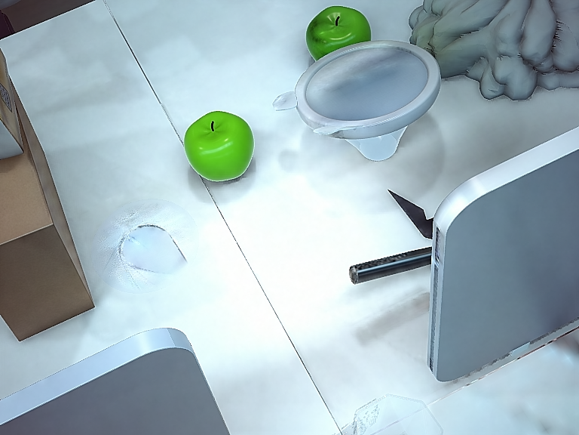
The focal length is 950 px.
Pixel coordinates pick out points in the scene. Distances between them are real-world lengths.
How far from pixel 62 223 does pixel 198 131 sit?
18.4cm

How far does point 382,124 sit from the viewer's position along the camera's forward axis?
3.276ft

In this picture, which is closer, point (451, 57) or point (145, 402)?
point (145, 402)

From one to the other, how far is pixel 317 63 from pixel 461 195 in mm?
466

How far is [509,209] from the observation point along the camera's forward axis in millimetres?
707

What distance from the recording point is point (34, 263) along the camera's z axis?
36.81 inches

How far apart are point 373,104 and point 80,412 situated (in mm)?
513

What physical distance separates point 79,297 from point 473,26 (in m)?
0.551

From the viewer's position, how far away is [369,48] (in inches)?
43.63

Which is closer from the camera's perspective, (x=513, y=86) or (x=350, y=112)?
(x=350, y=112)

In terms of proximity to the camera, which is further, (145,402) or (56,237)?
(56,237)

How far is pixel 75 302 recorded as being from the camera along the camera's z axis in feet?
3.340

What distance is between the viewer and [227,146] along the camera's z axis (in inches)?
41.60

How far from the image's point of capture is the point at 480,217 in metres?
0.695

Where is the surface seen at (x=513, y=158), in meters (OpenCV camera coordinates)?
(0.160, -0.042, 0.684)

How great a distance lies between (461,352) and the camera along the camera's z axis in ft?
2.904

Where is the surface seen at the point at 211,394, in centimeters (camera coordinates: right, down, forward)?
(-5.9, 13.3, 72.1)

